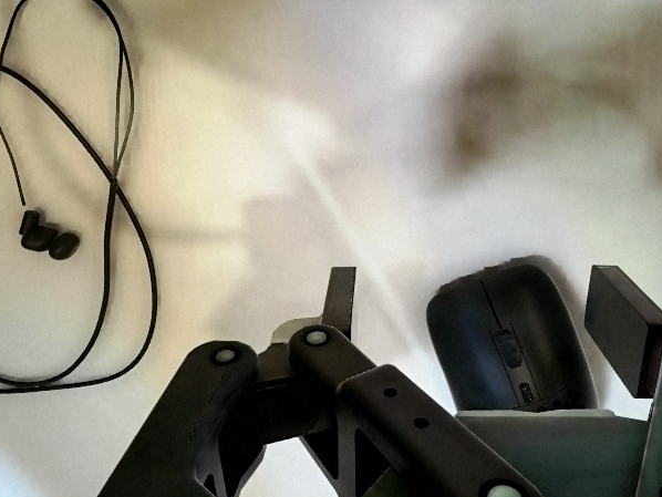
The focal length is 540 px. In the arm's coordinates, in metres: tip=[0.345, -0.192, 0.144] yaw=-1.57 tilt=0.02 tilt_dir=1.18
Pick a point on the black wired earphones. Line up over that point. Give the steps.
Black wired earphones: at (112, 180)
Spot straight below the gripper: (447, 217)
Offset right in the picture ≈ -0.133 m
Offset up in the picture ≈ 0.019 m
Picture right, in the arm's axes = (cos(yaw), sin(yaw)) = (cos(-1.57), sin(-1.57)) = (0.001, -1.000)
Picture up, in the arm's axes = (-sin(yaw), cos(yaw)) = (1.000, 0.001)
Move = offset right × picture right + offset up × picture up = -0.133 × (0.001, -1.000) + 0.019 × (1.000, 0.001) = (0.019, 0.133) m
Target = tip + move = (0.345, -0.192) + (0.019, 0.133) = (0.364, -0.059) m
Length of the move = √(0.019² + 0.133²) = 0.134 m
Lined up before moving (within 0.02 m)? 0.134 ≥ 0.02, so no
